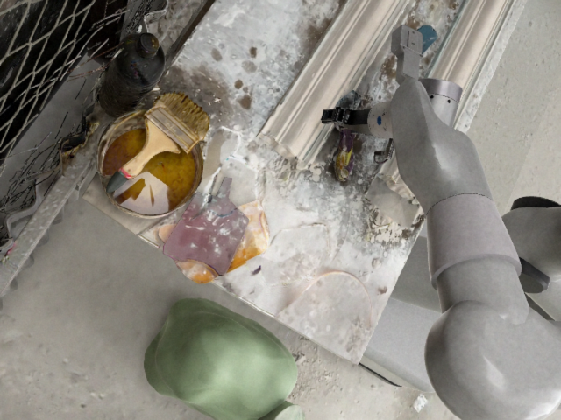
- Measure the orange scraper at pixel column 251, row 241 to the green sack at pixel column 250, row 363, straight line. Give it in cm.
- 33.7 centimetres
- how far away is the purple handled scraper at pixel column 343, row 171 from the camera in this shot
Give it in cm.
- 102.0 centimetres
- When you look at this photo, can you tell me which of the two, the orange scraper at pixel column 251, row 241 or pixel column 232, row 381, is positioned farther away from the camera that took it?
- pixel column 232, row 381
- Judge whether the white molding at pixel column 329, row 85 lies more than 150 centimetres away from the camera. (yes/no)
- no
